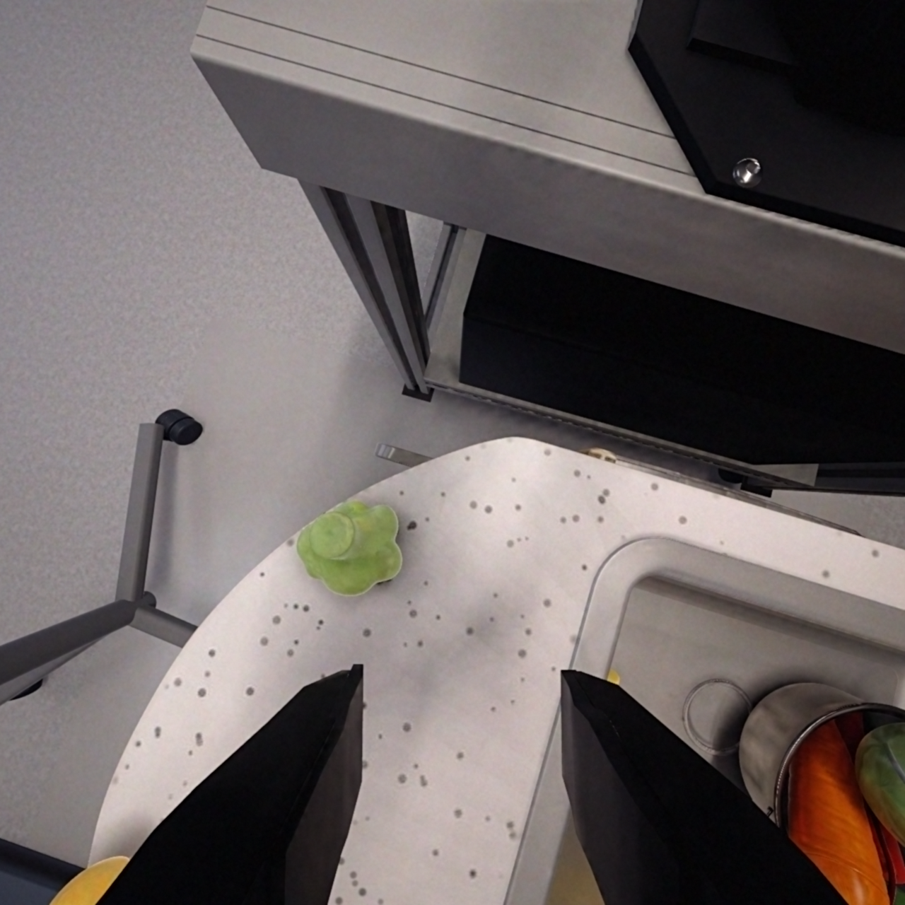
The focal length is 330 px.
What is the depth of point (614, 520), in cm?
13.9
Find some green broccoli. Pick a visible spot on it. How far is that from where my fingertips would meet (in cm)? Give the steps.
Where the fingertips would meet: at (461, 721), depth ≈ 7.6 cm
Green broccoli: at (341, 534), depth ≈ 9.7 cm
Ahead = object depth − fingertip depth = 9.7 − 7.6 = 2.1 cm
Right of the fingertips ≈ -3.5 cm
Down from the fingertips ≈ -3.9 cm
Straight-line distance = √(ahead² + right² + down²) = √(2.1² + (-3.5)² + (-3.9)²) = 5.6 cm
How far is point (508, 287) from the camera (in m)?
0.28
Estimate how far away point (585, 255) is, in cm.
14.5
